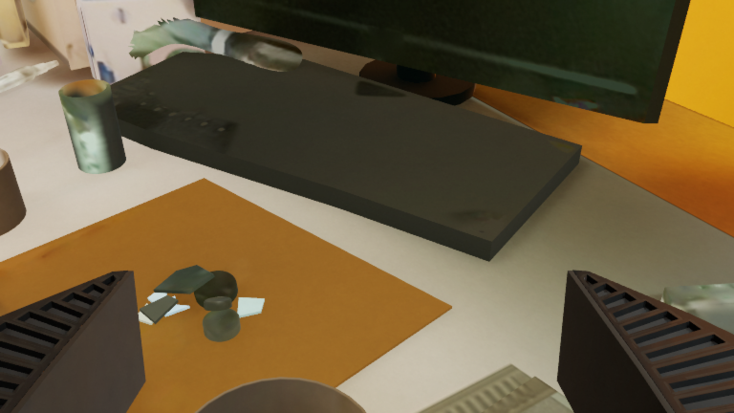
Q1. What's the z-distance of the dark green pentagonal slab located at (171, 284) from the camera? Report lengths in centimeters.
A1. 41.4 cm.

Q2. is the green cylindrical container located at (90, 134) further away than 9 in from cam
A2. Yes.

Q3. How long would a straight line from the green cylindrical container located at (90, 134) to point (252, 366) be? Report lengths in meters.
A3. 0.262 m.

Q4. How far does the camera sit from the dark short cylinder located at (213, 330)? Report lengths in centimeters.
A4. 37.9 cm.

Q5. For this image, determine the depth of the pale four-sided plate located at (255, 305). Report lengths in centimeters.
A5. 40.6 cm.

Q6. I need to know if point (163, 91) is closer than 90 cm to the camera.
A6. Yes.

